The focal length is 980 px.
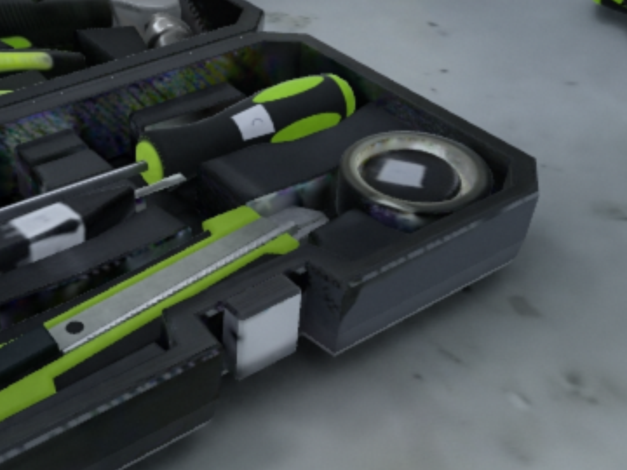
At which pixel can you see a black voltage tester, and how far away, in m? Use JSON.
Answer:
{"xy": [44, 232], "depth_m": 0.304}

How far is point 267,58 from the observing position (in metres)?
0.420

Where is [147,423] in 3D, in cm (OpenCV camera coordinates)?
(-4.5, 5.1, 25.9)

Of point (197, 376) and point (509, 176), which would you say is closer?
point (197, 376)

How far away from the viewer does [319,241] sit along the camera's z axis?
31.5 centimetres

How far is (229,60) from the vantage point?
0.407 m

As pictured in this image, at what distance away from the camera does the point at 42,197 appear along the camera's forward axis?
13.04 inches

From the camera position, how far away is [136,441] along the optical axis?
0.853ft

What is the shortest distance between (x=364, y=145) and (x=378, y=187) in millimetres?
21

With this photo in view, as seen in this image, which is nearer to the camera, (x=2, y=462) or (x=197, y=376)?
(x=2, y=462)

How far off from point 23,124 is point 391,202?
0.455ft

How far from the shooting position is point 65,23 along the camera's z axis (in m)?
0.449

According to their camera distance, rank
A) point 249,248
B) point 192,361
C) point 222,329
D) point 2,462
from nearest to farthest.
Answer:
point 2,462
point 192,361
point 222,329
point 249,248

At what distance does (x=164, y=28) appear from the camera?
1.427 ft

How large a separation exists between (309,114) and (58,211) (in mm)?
112

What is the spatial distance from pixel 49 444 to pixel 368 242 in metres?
0.125

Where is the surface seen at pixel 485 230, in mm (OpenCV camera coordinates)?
(56, -1, 324)

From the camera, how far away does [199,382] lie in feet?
0.867
